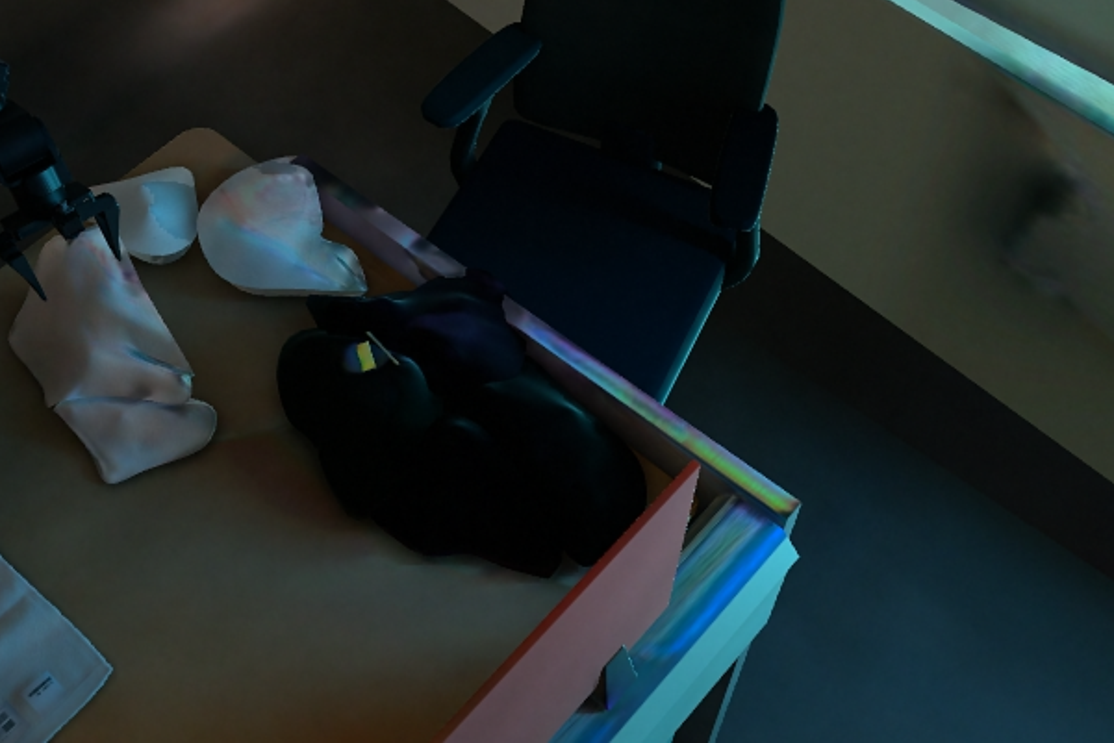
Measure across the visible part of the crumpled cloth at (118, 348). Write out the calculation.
Actual span ≈ 18.0 cm
Edges: (43, 389), (164, 323)
Apparent span = sqrt((164 - 43)^2 + (389 - 323)^2) = 138 px
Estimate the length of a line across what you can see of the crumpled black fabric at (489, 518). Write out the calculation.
Actual span ≈ 20.5 cm
Edges: (409, 464), (559, 565)
Apparent span = sqrt((559 - 409)^2 + (565 - 464)^2) = 181 px
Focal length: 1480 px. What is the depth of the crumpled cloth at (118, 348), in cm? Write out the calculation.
Depth = focal length * actual span / apparent span = 1480 * 18.0 / 138 = 193.0 cm
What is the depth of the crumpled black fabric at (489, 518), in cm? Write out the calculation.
Depth = focal length * actual span / apparent span = 1480 * 20.5 / 181 = 167.6 cm
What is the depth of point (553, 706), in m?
1.418
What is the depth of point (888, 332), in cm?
276.9
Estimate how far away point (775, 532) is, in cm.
165.0
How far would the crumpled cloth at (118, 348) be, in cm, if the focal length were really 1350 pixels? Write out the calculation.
Depth = focal length * actual span / apparent span = 1350 * 18.0 / 138 = 176.1 cm
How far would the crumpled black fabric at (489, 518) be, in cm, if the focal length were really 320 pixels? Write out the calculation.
Depth = focal length * actual span / apparent span = 320 * 20.5 / 181 = 36.2 cm
